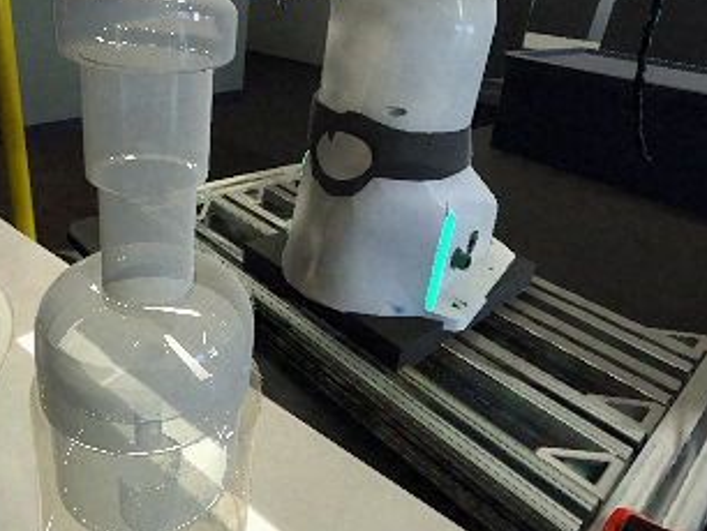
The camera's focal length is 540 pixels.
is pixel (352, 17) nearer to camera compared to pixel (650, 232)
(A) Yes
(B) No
A
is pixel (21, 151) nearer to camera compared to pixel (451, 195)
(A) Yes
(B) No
B
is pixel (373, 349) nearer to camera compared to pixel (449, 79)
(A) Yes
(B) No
B
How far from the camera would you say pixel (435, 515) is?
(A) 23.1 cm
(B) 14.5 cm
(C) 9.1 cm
A
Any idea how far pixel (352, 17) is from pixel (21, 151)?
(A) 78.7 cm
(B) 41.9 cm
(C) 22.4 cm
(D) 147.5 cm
D
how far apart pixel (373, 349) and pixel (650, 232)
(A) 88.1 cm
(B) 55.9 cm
B
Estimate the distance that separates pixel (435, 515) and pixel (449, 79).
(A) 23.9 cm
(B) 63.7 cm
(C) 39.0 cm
A
